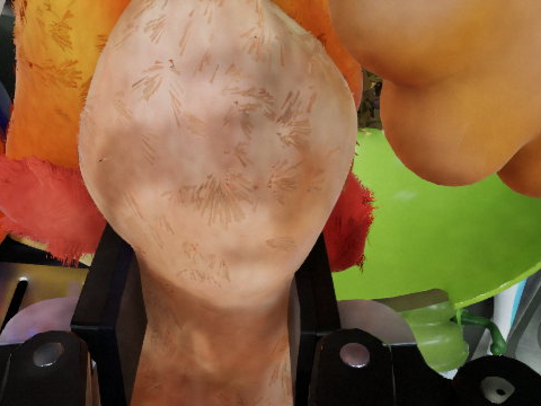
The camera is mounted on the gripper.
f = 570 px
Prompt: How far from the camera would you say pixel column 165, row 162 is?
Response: Around 9.2 centimetres

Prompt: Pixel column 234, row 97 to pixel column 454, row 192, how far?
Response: Around 22.3 centimetres

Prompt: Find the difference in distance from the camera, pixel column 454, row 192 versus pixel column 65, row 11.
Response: Around 19.2 centimetres

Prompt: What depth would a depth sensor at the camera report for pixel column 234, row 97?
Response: Around 8.6 centimetres

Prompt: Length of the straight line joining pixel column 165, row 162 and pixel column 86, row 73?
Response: Around 2.4 centimetres

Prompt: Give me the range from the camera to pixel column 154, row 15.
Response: Around 8.9 centimetres

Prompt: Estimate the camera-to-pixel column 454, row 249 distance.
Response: Around 27.7 centimetres

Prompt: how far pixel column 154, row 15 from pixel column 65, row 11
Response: Around 1.7 centimetres

